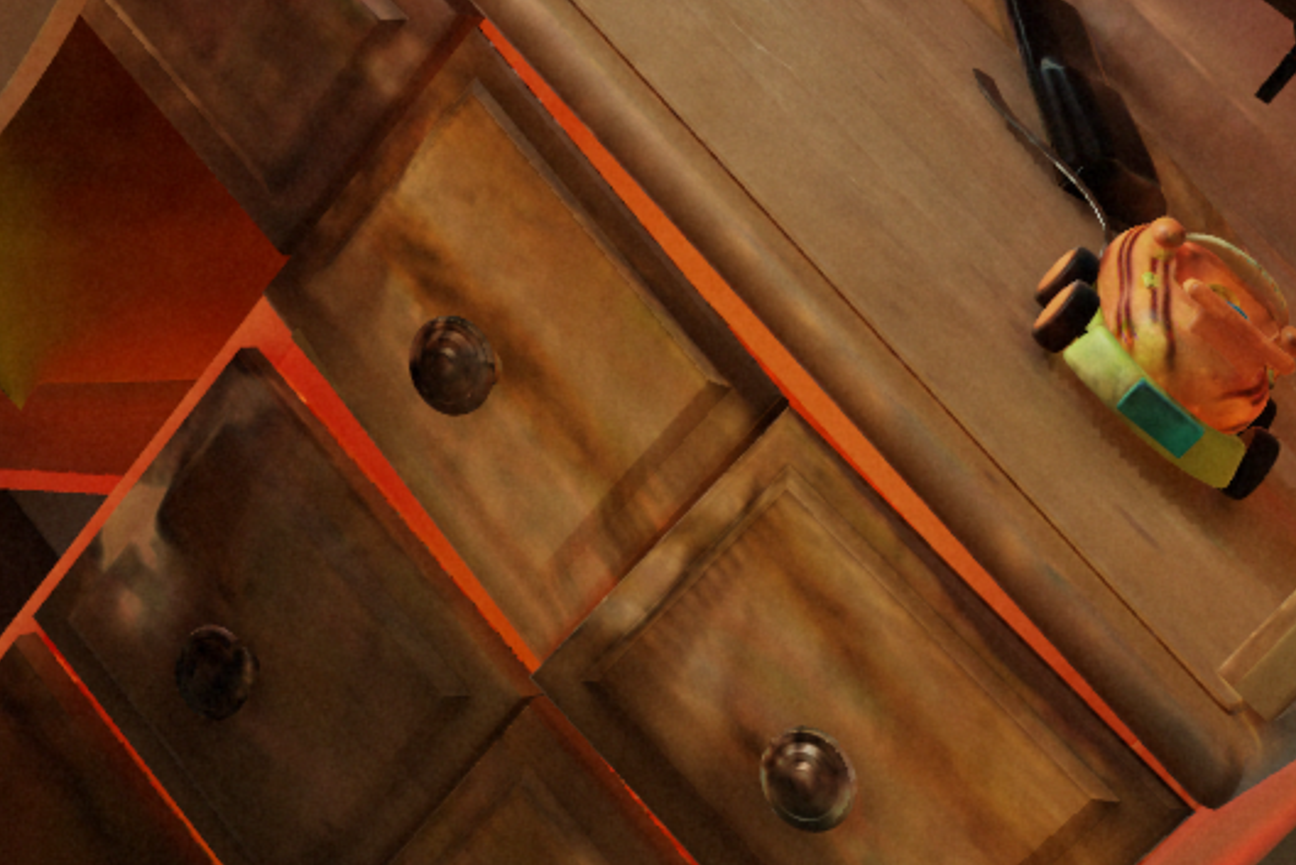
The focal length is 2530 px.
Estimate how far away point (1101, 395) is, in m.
0.88
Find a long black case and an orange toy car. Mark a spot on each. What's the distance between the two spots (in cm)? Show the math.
Long black case: at (1120, 165), depth ≈ 112.0 cm
Orange toy car: at (1211, 361), depth ≈ 87.0 cm
Difference across the image ≈ 8.2 cm
Depth difference = 112.0 - 87.0 = 25.0 cm
Total distance = √(difference across the image² + depth difference²) = √(8.2² + 25.0²) = 26.3 cm
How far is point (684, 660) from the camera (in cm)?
82.4
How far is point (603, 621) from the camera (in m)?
0.84
